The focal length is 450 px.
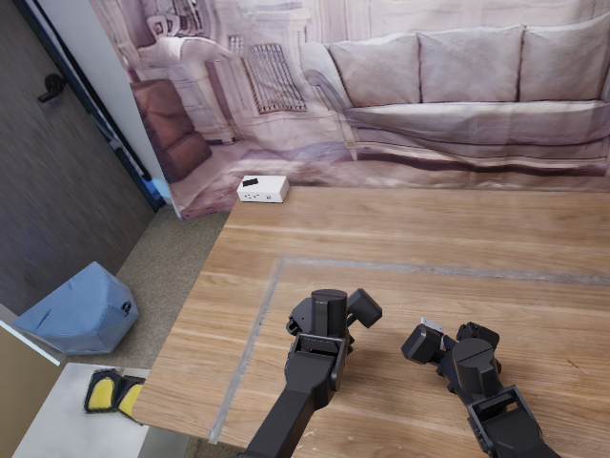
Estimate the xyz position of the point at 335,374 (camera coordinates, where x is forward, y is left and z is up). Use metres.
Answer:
(0.621, -0.043, -0.201)

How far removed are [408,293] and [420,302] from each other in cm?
3.7

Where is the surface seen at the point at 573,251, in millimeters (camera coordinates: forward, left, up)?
(1006, -600, -50)

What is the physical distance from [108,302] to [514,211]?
1.527 meters

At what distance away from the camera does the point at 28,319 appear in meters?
1.840

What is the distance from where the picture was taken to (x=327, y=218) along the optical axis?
1248 mm

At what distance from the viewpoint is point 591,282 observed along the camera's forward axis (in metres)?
0.947

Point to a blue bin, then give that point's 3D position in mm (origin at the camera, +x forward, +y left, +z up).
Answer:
(97,301), at (1818, 838, -291)

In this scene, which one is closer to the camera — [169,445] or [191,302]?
[191,302]

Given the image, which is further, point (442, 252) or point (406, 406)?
point (442, 252)

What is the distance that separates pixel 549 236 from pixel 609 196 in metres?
0.193

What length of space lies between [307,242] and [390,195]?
27.0 centimetres

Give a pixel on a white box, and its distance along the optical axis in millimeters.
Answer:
[247, 192], 1332 millimeters

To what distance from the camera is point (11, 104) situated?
192.1 cm

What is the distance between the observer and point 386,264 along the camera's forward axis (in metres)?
1.098

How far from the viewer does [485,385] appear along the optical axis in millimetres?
627

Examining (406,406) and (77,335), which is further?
(77,335)

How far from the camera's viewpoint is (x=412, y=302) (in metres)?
1.013

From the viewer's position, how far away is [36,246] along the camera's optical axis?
2.075 m
